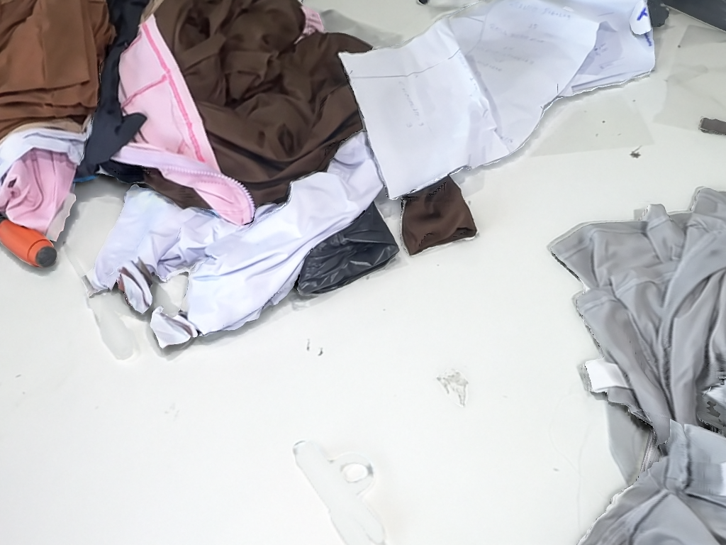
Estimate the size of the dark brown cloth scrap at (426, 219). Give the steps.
True span: about 7.7 cm
Endpoints: (398, 232), (466, 202)
Apparent span = sqrt((466 - 398)^2 + (232 - 202)^2) = 74 px
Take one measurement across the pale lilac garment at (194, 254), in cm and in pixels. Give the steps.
True span: about 29.5 cm
Endpoints: (83, 284), (365, 209)
Apparent span = sqrt((365 - 83)^2 + (284 - 209)^2) = 292 px
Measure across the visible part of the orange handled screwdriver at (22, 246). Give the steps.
True span: about 3.2 cm
Endpoints: (18, 257), (31, 229)
Apparent span = sqrt((31 - 18)^2 + (257 - 229)^2) = 31 px
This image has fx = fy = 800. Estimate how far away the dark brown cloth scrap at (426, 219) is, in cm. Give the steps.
Depth = focal length * true span / apparent span = 800 * 7.7 / 74 = 83.2 cm
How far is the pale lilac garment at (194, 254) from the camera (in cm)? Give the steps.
Depth = focal length * true span / apparent span = 800 * 29.5 / 292 = 80.8 cm
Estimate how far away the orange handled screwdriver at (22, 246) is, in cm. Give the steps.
Depth = focal length * true span / apparent span = 800 * 3.2 / 31 = 82.6 cm
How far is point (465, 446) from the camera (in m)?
0.676
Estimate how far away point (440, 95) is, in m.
0.898
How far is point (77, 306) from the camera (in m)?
0.802
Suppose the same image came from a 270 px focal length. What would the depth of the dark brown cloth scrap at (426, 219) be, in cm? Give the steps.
Depth = focal length * true span / apparent span = 270 * 7.7 / 74 = 28.1 cm
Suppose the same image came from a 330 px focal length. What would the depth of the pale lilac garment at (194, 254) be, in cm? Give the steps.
Depth = focal length * true span / apparent span = 330 * 29.5 / 292 = 33.3 cm
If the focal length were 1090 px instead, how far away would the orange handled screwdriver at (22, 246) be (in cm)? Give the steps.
Depth = focal length * true span / apparent span = 1090 * 3.2 / 31 = 112.5 cm
